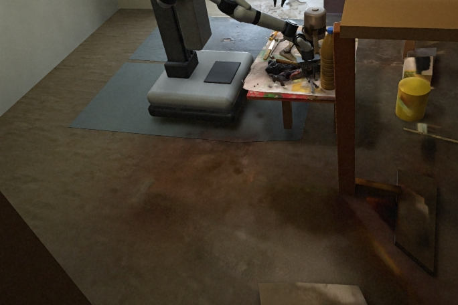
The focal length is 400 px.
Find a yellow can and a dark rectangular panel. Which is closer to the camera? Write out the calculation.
Yellow can: at (411, 105), depth ≈ 192.1 cm
Dark rectangular panel: at (410, 241), depth ≈ 146.3 cm
Depths: 146.3 < 192.1
Closer: dark rectangular panel
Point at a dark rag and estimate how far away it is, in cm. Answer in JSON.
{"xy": [269, 69], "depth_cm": 190.6}
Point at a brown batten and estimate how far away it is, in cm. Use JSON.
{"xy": [370, 185], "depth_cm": 166.4}
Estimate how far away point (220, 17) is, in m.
3.076
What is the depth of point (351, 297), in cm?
133.5
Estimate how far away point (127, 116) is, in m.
2.257
